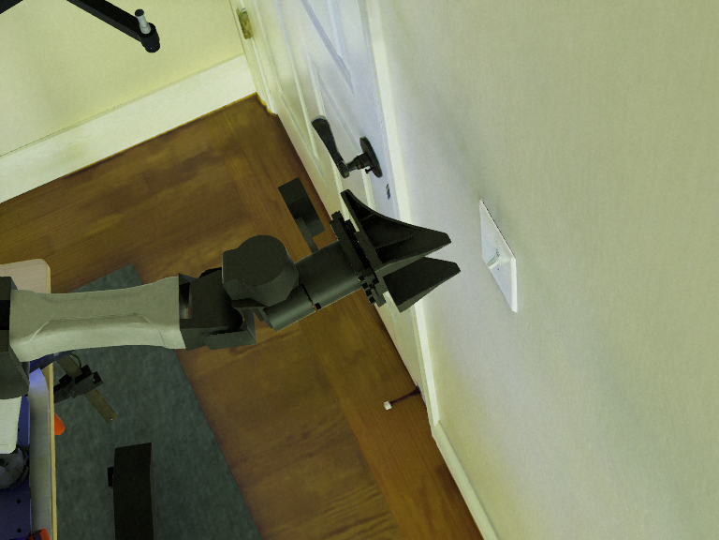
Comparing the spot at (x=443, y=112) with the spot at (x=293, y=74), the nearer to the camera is the spot at (x=443, y=112).
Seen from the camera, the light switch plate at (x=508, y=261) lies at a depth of 149 cm.
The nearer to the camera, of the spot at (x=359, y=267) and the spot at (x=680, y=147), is the spot at (x=680, y=147).
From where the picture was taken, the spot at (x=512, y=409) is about 189 cm away.
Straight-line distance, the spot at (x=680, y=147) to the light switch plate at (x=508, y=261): 60 cm.
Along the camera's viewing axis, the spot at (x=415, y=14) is 143 cm out.
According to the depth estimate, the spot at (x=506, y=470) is 217 cm from the camera.
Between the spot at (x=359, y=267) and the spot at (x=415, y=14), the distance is 26 cm.
